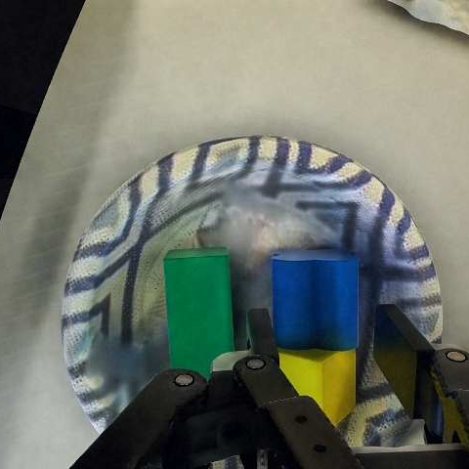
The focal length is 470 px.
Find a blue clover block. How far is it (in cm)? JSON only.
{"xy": [325, 309], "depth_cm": 19.0}
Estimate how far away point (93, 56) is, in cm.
20.7
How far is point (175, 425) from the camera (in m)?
0.104
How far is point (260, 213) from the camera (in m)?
0.214
